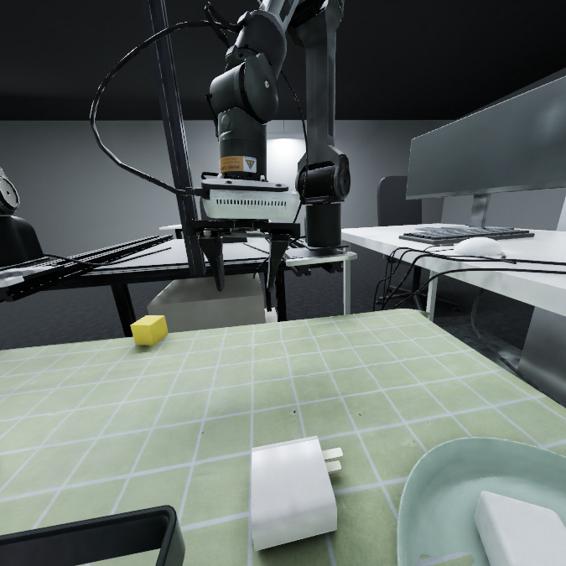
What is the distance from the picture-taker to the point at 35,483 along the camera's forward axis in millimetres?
186

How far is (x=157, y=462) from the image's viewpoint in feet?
0.632

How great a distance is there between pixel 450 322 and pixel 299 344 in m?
1.737

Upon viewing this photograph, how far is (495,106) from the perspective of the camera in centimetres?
66.1

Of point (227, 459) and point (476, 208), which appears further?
point (476, 208)

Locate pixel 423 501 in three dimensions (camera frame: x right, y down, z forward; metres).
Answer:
(0.094, 0.145, 0.149)

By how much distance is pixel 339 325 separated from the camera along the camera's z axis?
0.378 metres

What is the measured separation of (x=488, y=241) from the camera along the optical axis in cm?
42.2

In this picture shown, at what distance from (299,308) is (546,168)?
62.66 inches

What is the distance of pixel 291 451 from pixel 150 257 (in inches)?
28.61

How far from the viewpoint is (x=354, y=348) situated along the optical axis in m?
0.316

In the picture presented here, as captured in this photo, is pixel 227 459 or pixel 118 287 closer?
pixel 227 459

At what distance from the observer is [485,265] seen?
355mm

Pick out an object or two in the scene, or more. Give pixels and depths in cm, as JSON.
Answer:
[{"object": "yellow cube", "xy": [155, 327], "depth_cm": 35.9}, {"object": "screen", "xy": [524, 142], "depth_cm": 61.0}, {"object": "keyboard", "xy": [495, 234], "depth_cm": 57.3}]

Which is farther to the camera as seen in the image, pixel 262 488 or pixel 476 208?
pixel 476 208

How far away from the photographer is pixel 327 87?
1.136 ft

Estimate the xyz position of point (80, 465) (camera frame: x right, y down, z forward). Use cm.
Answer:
(-16.6, 15.0, 19.5)

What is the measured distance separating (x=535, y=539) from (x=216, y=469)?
19.3 cm
